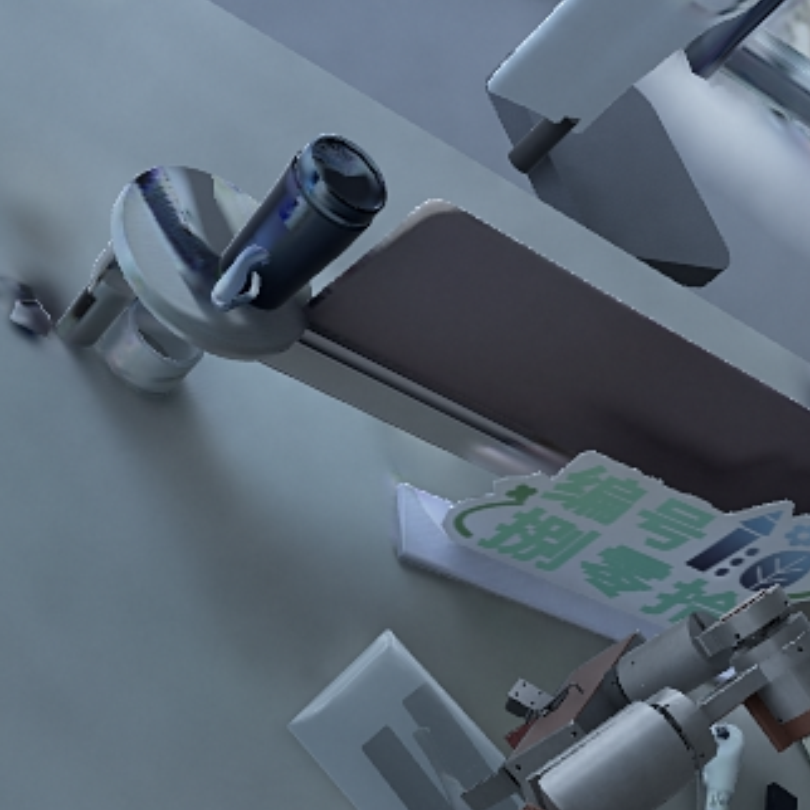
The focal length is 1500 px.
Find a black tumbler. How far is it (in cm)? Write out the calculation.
Pixel: (308, 245)
Edges: (256, 211), (319, 274)
Apparent size = √((319 - 256)² + (274 - 211)²) = 89 px
Physical size ≈ 7.3 cm
Depth = focal length · physical size / apparent size = 1500 · 7.3 / 89 = 123.0 cm
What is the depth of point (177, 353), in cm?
142.8
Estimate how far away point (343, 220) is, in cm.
121.9
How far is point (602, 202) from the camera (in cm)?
267.4
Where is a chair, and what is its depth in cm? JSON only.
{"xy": [562, 144], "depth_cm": 268.7}
